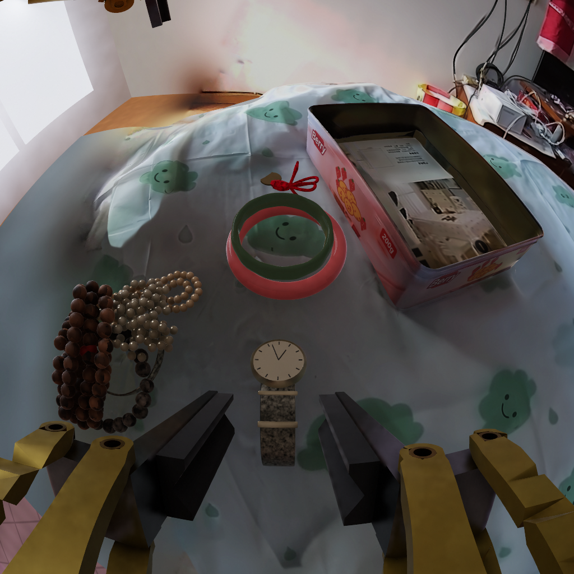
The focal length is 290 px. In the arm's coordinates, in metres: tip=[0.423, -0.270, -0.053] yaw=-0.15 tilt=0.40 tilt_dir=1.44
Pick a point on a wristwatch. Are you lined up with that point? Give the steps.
Wristwatch: pixel (283, 362)
Going straight down, the gripper lands at: (278, 418)
Gap right in the image ≈ 0.003 m
Gap up in the image ≈ 0.024 m
Image right, in the arm's axes = (cos(yaw), sin(yaw)) = (cos(-0.15), sin(-0.15)) = (0.989, -0.149)
Image up, in the arm's axes = (-sin(yaw), cos(yaw)) = (0.149, 0.989)
Move = gap right × image right + gap up × image up = 0.003 × (0.989, -0.149) + 0.024 × (0.149, 0.989) = (0.007, 0.023) m
Goal = tip + move = (0.423, -0.270) + (0.007, 0.023) = (0.430, -0.247) m
Length of the move = √(0.007² + 0.023²) = 0.024 m
Lined up (within 0.02 m)? 0.024 ≥ 0.02, so no
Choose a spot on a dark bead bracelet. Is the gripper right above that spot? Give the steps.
Dark bead bracelet: pixel (147, 384)
Going straight down, the gripper lands at: (278, 418)
Gap right in the image ≈ -0.074 m
Gap up in the image ≈ 0.012 m
Image right, in the arm's axes = (cos(yaw), sin(yaw)) = (cos(-0.15), sin(-0.15)) = (0.989, -0.149)
Image up, in the arm's axes = (-sin(yaw), cos(yaw)) = (0.149, 0.989)
Move = gap right × image right + gap up × image up = -0.074 × (0.989, -0.149) + 0.012 × (0.149, 0.989) = (-0.071, 0.023) m
Goal = tip + move = (0.423, -0.270) + (-0.071, 0.023) = (0.352, -0.247) m
Length of the move = √((-0.071)² + 0.023²) = 0.075 m
Lined up (within 0.02 m)? 0.075 ≥ 0.02, so no
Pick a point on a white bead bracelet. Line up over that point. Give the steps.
White bead bracelet: pixel (135, 324)
Going straight down, the gripper lands at: (278, 418)
Gap right in the image ≈ -0.079 m
Gap up in the image ≈ 0.044 m
Image right, in the arm's axes = (cos(yaw), sin(yaw)) = (cos(-0.15), sin(-0.15)) = (0.989, -0.149)
Image up, in the arm's axes = (-sin(yaw), cos(yaw)) = (0.149, 0.989)
Move = gap right × image right + gap up × image up = -0.079 × (0.989, -0.149) + 0.044 × (0.149, 0.989) = (-0.072, 0.055) m
Goal = tip + move = (0.423, -0.270) + (-0.072, 0.055) = (0.351, -0.215) m
Length of the move = √((-0.072)² + 0.055²) = 0.091 m
Lined up already (within 0.02 m)? 0.091 ≥ 0.02, so no
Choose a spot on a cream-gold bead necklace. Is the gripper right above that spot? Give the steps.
Cream-gold bead necklace: pixel (176, 309)
Going straight down, the gripper lands at: (278, 418)
Gap right in the image ≈ -0.068 m
Gap up in the image ≈ 0.066 m
Image right, in the arm's axes = (cos(yaw), sin(yaw)) = (cos(-0.15), sin(-0.15)) = (0.989, -0.149)
Image up, in the arm's axes = (-sin(yaw), cos(yaw)) = (0.149, 0.989)
Move = gap right × image right + gap up × image up = -0.068 × (0.989, -0.149) + 0.066 × (0.149, 0.989) = (-0.057, 0.075) m
Goal = tip + move = (0.423, -0.270) + (-0.057, 0.075) = (0.366, -0.195) m
Length of the move = √((-0.057)² + 0.075²) = 0.094 m
Lined up (within 0.02 m)? 0.094 ≥ 0.02, so no
